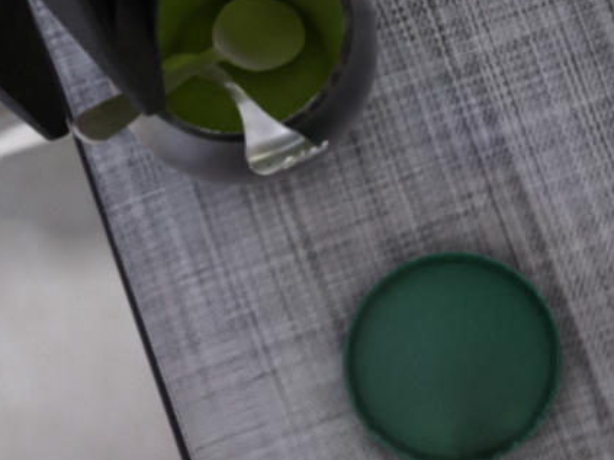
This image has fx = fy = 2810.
- How far do you reckon the dark green disc located at (457, 396) is from the utensil located at (267, 21)?
a: 17 centimeters b: 36 centimeters
- a
- Give me the depth of the dark green disc located at (457, 396).
a: 312 centimeters b: 112 centimeters c: 187 centimeters
- b
- Give me the range from the camera to the silver fork located at (262, 155).
a: 487 centimeters b: 46 centimeters c: 222 centimeters d: 101 centimeters
- d
- What distance separates the utensil located at (267, 21) from the camera?
a: 262 centimeters b: 112 centimeters c: 73 centimeters d: 171 centimeters
- b
- How far from the camera would you say pixel (347, 113) is?
a: 105 centimeters b: 56 centimeters c: 200 centimeters d: 29 centimeters
- a
- Find the depth of pixel (167, 344).
a: 65 centimeters b: 37 centimeters c: 198 centimeters d: 113 centimeters
- d
- Pixel (338, 308) — depth?
a: 170 centimeters b: 113 centimeters
- b
- What distance separates the silver fork located at (262, 155) from pixel (187, 44)?
a: 33 centimeters b: 8 centimeters c: 21 centimeters d: 13 centimeters
- d
